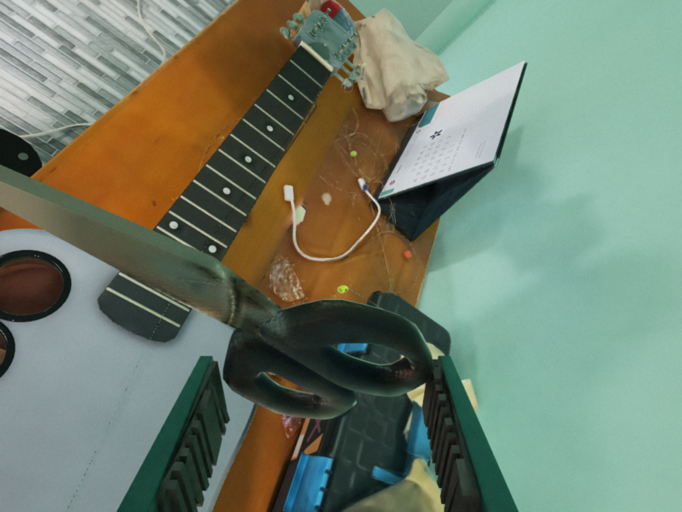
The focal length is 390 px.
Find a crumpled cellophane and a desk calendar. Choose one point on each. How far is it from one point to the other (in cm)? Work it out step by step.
Crumpled cellophane: at (280, 278), depth ~ 45.8 cm
Desk calendar: at (467, 118), depth ~ 56.9 cm
Difference in the image plane ~ 34.5 cm
Depth difference = 56.9 - 45.8 = 11.1 cm
Straight-line distance = sqrt(difference in the image plane**2 + depth difference**2) = sqrt(34.5**2 + 11.1**2) = 36.2 cm
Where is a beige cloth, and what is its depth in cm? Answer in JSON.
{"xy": [405, 75], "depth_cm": 60.9}
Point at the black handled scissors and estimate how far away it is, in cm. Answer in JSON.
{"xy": [290, 339], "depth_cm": 10.7}
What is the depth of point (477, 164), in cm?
45.8
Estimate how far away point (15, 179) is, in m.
0.075
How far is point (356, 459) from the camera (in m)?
0.336
